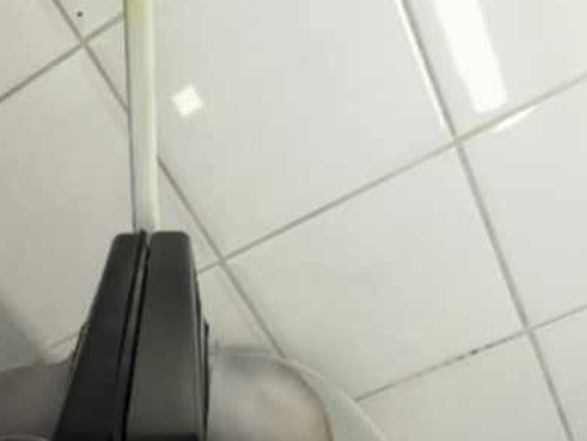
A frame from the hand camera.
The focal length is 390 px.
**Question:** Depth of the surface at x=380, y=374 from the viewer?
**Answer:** 23.5 cm.

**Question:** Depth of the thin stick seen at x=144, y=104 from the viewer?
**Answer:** 5.2 cm.

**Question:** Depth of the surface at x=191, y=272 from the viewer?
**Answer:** 5.4 cm.

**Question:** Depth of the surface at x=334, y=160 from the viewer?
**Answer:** 17.5 cm.

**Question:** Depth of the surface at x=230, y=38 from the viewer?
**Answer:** 14.1 cm.

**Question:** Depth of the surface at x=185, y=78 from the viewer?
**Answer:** 14.2 cm.

